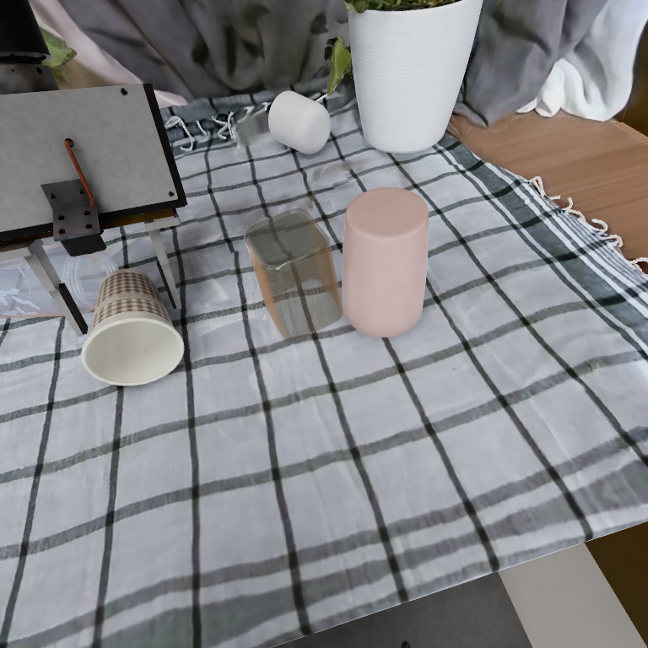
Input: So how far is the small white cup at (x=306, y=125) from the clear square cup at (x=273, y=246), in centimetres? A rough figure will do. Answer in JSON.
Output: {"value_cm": 28}
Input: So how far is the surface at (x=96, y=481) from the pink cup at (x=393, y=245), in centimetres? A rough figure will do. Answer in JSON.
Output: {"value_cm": 28}
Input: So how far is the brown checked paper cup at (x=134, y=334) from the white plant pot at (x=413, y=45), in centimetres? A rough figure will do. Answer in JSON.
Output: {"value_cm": 41}
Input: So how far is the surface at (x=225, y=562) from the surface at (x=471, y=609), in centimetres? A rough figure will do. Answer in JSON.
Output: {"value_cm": 44}
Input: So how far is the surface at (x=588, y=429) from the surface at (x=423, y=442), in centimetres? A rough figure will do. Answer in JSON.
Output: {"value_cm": 12}
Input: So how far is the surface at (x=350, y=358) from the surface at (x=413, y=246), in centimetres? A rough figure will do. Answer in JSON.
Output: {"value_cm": 11}
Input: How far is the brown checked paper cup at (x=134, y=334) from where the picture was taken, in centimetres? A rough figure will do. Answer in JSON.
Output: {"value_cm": 34}
